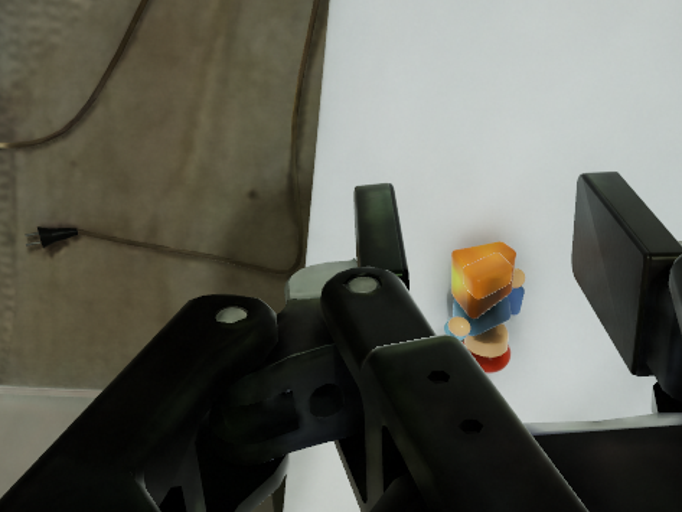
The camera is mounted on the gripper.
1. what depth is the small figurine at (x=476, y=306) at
22.6 cm.
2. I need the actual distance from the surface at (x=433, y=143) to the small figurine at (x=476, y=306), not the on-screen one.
4.2 cm.
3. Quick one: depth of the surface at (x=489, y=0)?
20.6 cm.
